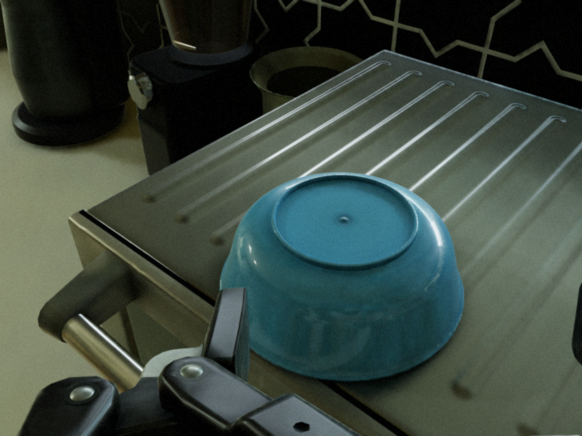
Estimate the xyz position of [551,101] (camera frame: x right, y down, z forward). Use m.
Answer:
(0.189, -0.084, 0.430)

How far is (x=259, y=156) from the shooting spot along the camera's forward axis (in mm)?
378

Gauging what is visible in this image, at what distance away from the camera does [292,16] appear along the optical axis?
746 mm

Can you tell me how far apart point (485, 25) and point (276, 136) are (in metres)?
0.305

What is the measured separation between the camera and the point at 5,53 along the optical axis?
1131 millimetres

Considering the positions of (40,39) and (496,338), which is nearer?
(496,338)

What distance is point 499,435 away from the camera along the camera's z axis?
225mm

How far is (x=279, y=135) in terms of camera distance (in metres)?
0.397

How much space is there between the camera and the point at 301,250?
9.82 inches

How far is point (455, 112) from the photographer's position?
1.368 feet

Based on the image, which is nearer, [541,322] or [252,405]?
[252,405]

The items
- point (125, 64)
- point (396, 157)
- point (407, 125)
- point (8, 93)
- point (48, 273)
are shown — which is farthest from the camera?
point (8, 93)

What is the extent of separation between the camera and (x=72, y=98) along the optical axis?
85.3 centimetres

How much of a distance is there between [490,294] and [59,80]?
0.724 metres

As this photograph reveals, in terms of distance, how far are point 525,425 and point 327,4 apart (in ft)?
1.900

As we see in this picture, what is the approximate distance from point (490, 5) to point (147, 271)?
0.445 metres

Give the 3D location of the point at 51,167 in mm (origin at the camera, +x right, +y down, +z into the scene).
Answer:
(-333, -71, 828)
